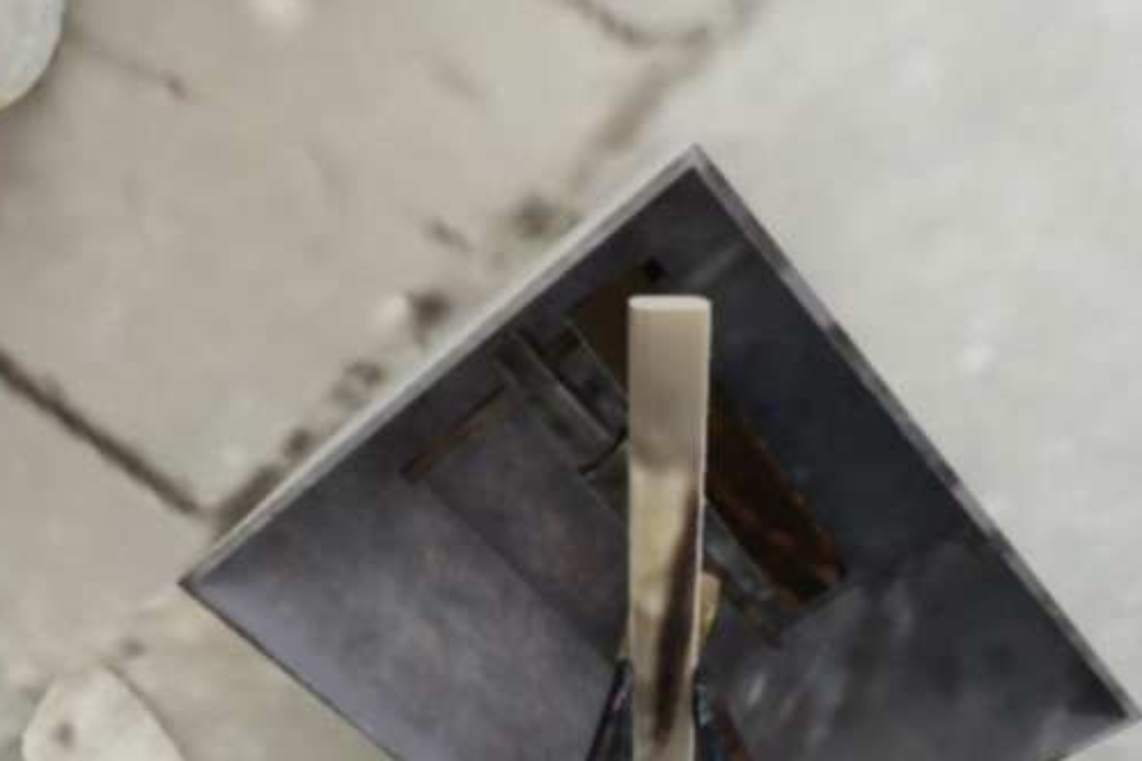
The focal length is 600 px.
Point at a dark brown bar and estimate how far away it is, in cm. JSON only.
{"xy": [748, 487], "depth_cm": 14.6}
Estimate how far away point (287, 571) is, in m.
0.113
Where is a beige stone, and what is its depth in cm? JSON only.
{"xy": [99, 725], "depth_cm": 17.6}
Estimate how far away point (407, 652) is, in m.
0.124
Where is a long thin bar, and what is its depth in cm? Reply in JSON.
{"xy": [661, 732], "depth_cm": 10.1}
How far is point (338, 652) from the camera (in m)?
0.112
